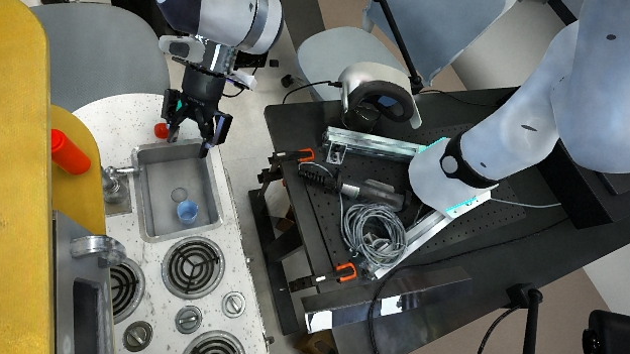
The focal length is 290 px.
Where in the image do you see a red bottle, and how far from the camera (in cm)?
(65, 148), 34.4 cm

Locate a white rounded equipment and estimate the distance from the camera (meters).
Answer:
(369,88), 0.623 meters

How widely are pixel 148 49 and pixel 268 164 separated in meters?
0.700

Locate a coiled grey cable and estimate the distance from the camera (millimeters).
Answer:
(402,237), 623 millimeters

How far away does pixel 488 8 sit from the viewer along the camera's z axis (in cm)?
104.8

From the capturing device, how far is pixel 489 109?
101.4 centimetres

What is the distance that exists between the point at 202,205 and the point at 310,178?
328mm

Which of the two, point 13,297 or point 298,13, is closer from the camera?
point 13,297

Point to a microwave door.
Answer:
[72, 278]

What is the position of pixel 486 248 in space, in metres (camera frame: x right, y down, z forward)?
(0.414, 0.174, 0.765)

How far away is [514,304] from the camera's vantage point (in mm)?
727

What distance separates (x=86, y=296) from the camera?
1.023ft

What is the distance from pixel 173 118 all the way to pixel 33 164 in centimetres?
31.9

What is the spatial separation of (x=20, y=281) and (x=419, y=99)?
0.944 meters

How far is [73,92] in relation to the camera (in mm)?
769

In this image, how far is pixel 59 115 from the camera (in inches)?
16.83

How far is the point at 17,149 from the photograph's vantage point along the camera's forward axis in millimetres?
245

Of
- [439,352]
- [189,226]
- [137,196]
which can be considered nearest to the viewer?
[137,196]

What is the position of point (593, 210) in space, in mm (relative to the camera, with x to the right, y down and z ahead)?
(753, 88, 875)

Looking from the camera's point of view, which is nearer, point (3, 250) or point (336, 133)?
point (3, 250)

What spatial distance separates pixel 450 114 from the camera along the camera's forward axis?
0.935m
